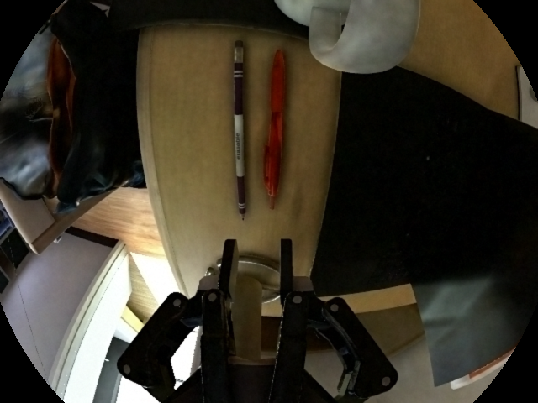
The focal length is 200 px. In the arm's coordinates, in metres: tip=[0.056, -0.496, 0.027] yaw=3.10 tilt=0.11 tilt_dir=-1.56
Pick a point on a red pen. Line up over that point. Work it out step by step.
Red pen: at (271, 178)
Where the gripper would land: (262, 185)
Gap right in the picture ≈ 0.008 m
Gap up in the picture ≈ 0.014 m
Picture right, in the arm's axes = (cos(yaw), sin(yaw)) = (cos(3.10), sin(3.10)) = (-0.999, 0.042)
Picture up, in the arm's axes = (-sin(yaw), cos(yaw)) = (-0.042, -0.999)
Move = gap right * picture right + gap up * picture up = 0.008 * (-0.999, 0.042) + 0.014 * (-0.042, -0.999) = (-0.009, -0.014) m
Target = tip + move = (0.056, -0.496) + (-0.009, -0.014) = (0.047, -0.510) m
Distance to move = sqrt((-0.009)^2 + (-0.014)^2) = 0.017 m
Already lined up (within 0.02 m)? 0.017 < 0.02, so yes
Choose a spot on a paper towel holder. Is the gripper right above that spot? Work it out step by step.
Paper towel holder: at (256, 261)
Where the gripper would land: (262, 185)
Gap right in the picture ≈ -0.009 m
Gap up in the picture ≈ -0.110 m
Picture right, in the arm's axes = (cos(yaw), sin(yaw)) = (cos(3.10), sin(3.10)) = (-0.999, 0.042)
Picture up, in the arm's axes = (-sin(yaw), cos(yaw)) = (-0.042, -0.999)
Move = gap right * picture right + gap up * picture up = -0.009 * (-0.999, 0.042) + (-0.110) * (-0.042, -0.999) = (0.014, 0.110) m
Target = tip + move = (0.056, -0.496) + (0.014, 0.110) = (0.070, -0.386) m
Distance to move = sqrt(0.014^2 + 0.110^2) = 0.111 m
Lined up (within 0.02 m)? 0.111 >= 0.02, so no
